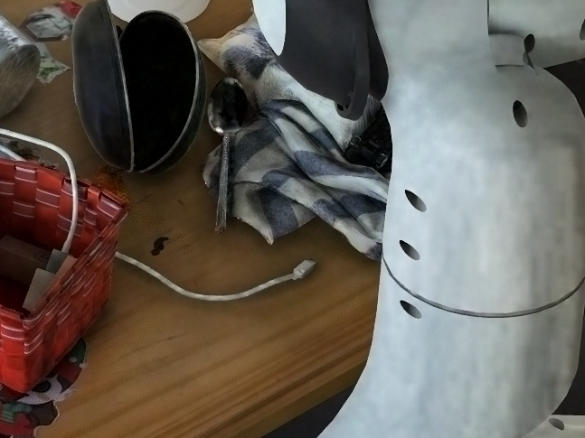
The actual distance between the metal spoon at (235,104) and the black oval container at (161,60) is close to 0.08 meters.
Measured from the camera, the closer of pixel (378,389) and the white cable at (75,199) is pixel (378,389).
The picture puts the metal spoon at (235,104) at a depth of 2.03 meters.
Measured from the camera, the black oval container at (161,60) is 2.07 meters away.
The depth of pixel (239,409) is 1.82 meters.
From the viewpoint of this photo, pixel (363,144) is 1.96 meters away.
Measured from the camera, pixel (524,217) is 1.37 meters away.
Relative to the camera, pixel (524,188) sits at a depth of 1.36 meters.
